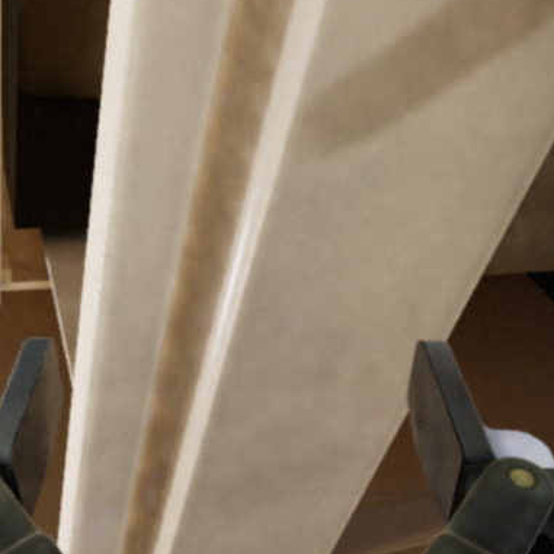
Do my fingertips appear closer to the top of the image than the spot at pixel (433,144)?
No
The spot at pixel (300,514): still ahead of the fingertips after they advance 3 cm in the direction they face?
Yes
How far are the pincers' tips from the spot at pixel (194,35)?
7.5 cm
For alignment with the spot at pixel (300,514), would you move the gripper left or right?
Right
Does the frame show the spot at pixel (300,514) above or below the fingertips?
Below
